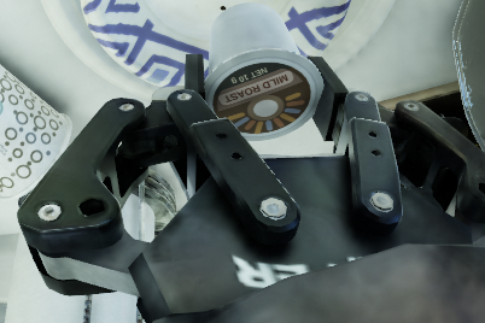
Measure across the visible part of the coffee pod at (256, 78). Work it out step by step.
True size ≈ 6.1 cm
Edges: (214, 19), (294, 131)
Size in pixels = sqrt((294 - 214)^2 + (131 - 19)^2) = 138 px
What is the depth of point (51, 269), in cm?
8.1
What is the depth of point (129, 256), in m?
0.080
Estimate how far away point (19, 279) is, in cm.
27.1
